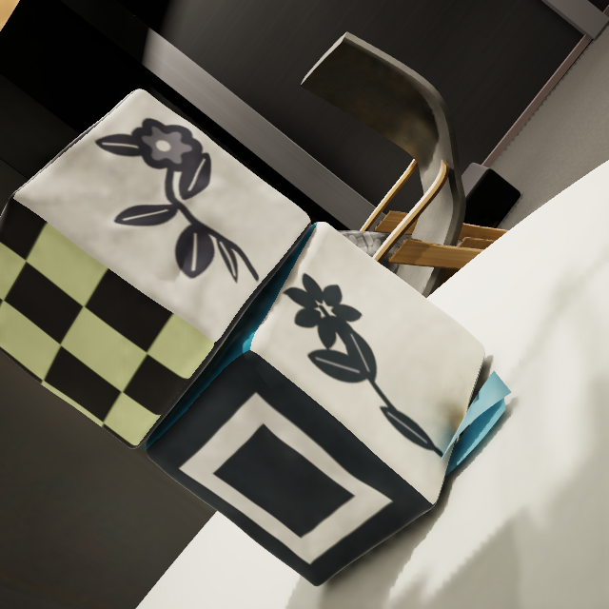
Of the point at (376, 365) and the point at (108, 587), is the latter farther from the camera?
Answer:
Yes
Determine the distance from the patterned cube at (355, 428) to the point at (461, 509). (in cm) No need to be exact.
Answer:
4 cm
Estimate depth: the patterned cube at (355, 428). (in cm) No need to be exact.
Answer:
29 cm
How far is the point at (475, 322) from where the picture was taken in cm? No need to be exact.
Answer:
40 cm
Which is closer to the camera if you compare the point at (33, 461) and the point at (461, 509)?
Answer:
The point at (461, 509)
I'd like the distance from the camera to the point at (236, 499). (in cm) No need to be exact.
Answer:
33 cm
